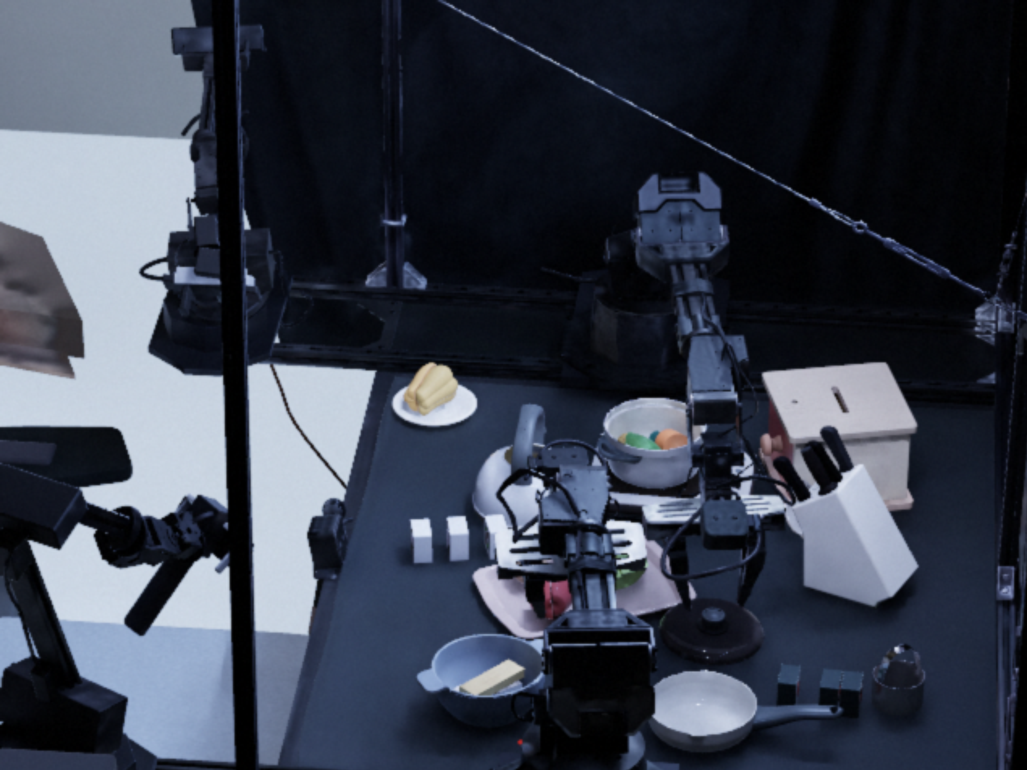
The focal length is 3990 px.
Find the distance between the white toy knife block seen at column 841, row 537 and the camera. No need to be exact. Spell it out.
=> Fourteen feet.
Would a ruler show the white toy knife block seen at column 841, row 537 as wider than 0.2 feet? (yes/no)
=> Yes.
